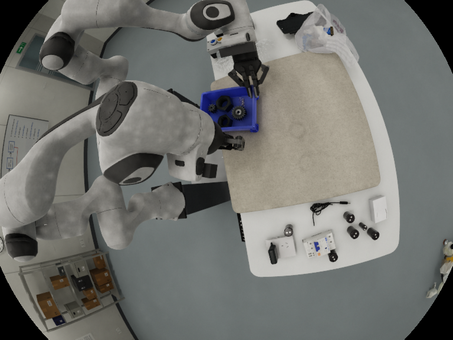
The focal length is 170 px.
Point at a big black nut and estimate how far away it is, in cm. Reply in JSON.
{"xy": [219, 101], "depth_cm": 56.4}
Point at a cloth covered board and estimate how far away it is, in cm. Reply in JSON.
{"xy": [325, 111], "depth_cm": 45.1}
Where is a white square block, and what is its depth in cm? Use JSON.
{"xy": [289, 249], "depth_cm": 50.7}
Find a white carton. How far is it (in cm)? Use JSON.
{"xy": [378, 211], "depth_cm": 37.5}
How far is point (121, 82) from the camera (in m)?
0.153
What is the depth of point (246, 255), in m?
1.320
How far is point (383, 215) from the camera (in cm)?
36.6
